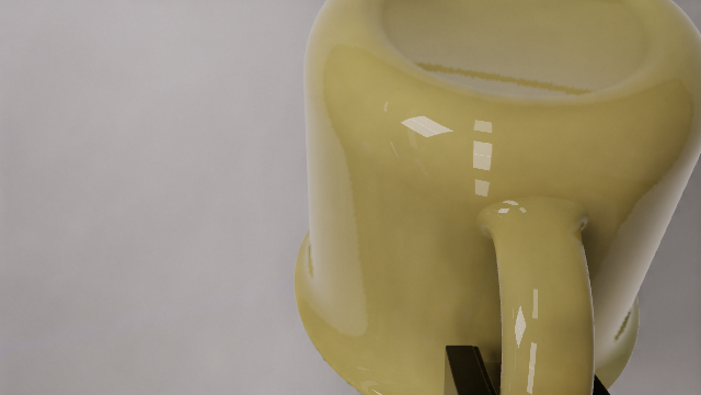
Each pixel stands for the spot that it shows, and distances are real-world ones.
(1) Give me the direct distance from pixel (157, 233) to pixel (36, 239).
Solution: around 4.6 cm
(2) Checking: how far is pixel (172, 345) from my camera right now?
Solution: around 30.2 cm
(3) What is the distance between the camera and pixel (273, 146)?
Solution: around 27.9 cm
(4) Find the distance between pixel (36, 239) and the camera.
Solution: around 29.1 cm
(5) Now find how far pixel (78, 233) is from pixel (15, 387).
Solution: around 7.2 cm
(6) How far is pixel (78, 233) from me, looking through this camera?
Solution: around 29.0 cm
(7) I want to know how far pixel (157, 233) is from the camera.
Solution: around 28.9 cm
(8) is pixel (15, 387) further away than 13 cm from cam
Answer yes or no.
Solution: yes
